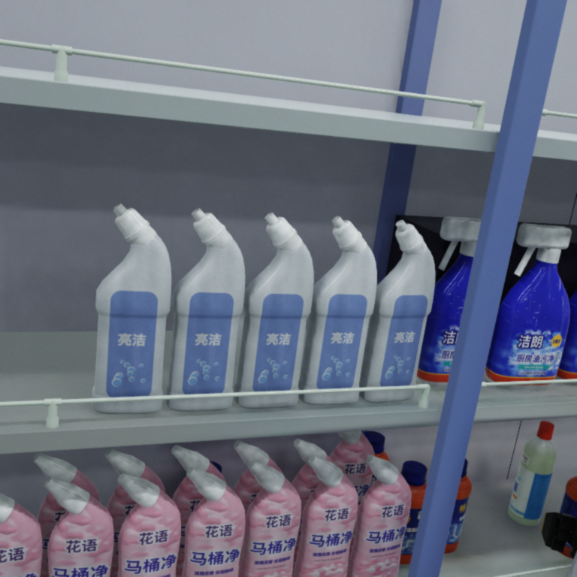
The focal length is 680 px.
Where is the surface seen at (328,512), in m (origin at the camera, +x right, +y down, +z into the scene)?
(0.056, 0.314, 0.961)

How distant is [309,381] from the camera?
2.917ft

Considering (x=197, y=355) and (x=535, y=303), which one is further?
(x=535, y=303)

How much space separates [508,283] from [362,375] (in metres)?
0.30

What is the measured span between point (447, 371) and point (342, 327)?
212 millimetres

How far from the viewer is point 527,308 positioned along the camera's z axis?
38.79 inches

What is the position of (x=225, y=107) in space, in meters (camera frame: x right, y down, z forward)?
(-0.065, -0.189, 0.712)

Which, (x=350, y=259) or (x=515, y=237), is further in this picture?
(x=515, y=237)

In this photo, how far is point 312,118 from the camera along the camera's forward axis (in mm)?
747

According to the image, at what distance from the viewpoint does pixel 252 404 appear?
33.92 inches

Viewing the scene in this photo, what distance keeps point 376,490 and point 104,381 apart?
0.43m

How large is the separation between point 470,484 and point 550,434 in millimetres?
205

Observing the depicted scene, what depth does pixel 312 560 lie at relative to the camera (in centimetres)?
98.0

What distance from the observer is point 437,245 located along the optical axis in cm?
101.4

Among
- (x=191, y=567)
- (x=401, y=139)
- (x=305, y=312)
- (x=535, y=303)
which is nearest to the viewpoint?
(x=401, y=139)

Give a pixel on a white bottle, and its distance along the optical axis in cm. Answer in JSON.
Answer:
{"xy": [270, 309], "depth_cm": 82.7}

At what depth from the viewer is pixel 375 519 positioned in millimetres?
985

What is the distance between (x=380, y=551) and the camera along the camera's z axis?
1005mm
